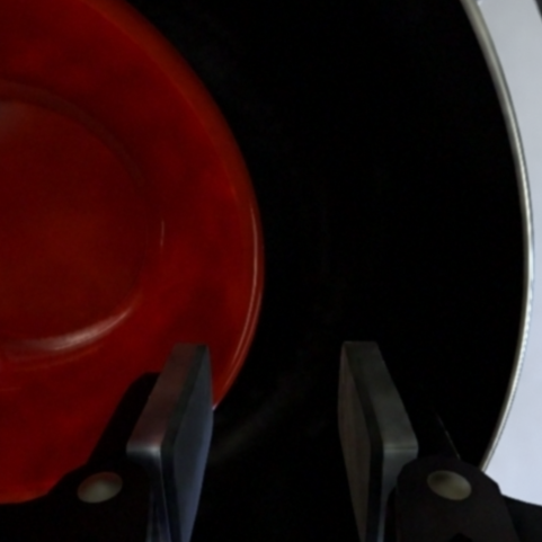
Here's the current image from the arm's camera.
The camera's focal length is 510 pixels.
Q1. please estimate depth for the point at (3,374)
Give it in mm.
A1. 195 mm

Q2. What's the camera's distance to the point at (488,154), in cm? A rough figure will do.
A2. 11 cm

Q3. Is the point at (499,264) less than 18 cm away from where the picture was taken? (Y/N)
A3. Y

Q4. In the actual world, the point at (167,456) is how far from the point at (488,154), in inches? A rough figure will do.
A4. 3 in

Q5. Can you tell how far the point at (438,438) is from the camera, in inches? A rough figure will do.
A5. 3 in

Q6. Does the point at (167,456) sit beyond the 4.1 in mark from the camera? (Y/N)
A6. N

